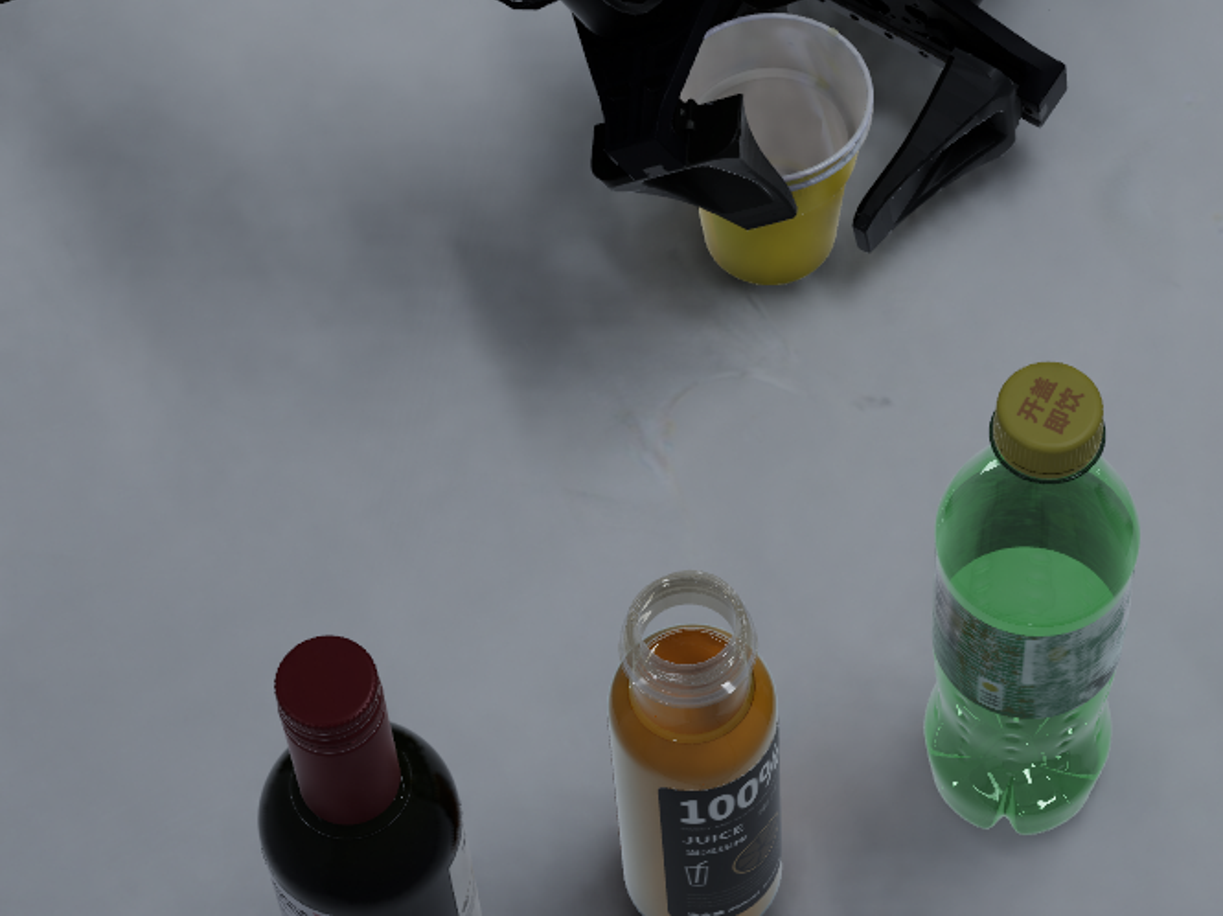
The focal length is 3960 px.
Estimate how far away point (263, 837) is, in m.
1.18
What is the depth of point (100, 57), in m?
1.51
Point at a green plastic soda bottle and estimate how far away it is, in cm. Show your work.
Position in the image: (1019, 707)
Edges: (930, 615), (1125, 635)
Size in the image = sqrt((1125 - 930)**2 + (635 - 615)**2) = 196 px
True size ~ 6.1 cm
Distance = focal length * true size / size in the image = 3960 * 6.1 / 196 = 123.2 cm
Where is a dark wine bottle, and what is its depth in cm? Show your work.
Position in the image: (361, 819)
Edges: (259, 836), (459, 798)
Size in the image = sqrt((459 - 259)**2 + (836 - 798)**2) = 204 px
True size ~ 6.0 cm
Distance = focal length * true size / size in the image = 3960 * 6.0 / 204 = 116.5 cm
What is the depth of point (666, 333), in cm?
143.9
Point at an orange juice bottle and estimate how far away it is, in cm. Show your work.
Position in the image: (692, 784)
Edges: (610, 746), (779, 741)
Size in the image = sqrt((779 - 610)**2 + (746 - 741)**2) = 169 px
True size ~ 5.3 cm
Distance = focal length * true size / size in the image = 3960 * 5.3 / 169 = 124.2 cm
